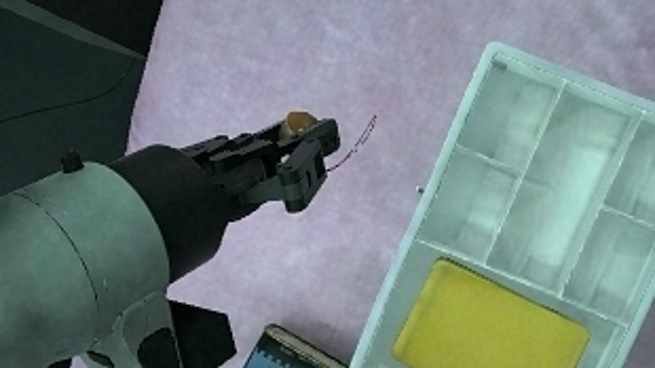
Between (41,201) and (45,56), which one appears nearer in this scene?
(41,201)

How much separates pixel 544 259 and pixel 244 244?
31.9cm

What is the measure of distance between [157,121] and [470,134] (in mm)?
354

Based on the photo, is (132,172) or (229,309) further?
(229,309)

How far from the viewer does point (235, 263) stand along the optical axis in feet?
2.408

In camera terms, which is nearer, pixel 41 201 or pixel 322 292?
pixel 41 201

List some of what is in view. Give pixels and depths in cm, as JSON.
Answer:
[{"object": "yellow sponge", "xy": [493, 335], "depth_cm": 46.6}]

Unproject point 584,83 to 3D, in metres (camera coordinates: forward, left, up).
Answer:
(0.455, -0.142, 0.056)

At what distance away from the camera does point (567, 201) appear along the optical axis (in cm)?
48.9

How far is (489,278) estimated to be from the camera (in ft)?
1.627

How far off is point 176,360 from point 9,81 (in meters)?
1.134

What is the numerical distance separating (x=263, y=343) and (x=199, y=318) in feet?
0.837

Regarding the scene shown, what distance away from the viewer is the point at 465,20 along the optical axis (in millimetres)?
706

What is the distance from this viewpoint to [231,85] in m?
0.739

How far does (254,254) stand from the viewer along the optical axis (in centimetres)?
73.1

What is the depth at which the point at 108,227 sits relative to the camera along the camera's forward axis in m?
0.378

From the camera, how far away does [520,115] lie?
0.494 metres

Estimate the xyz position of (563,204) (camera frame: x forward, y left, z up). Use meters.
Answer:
(0.490, -0.141, -0.012)
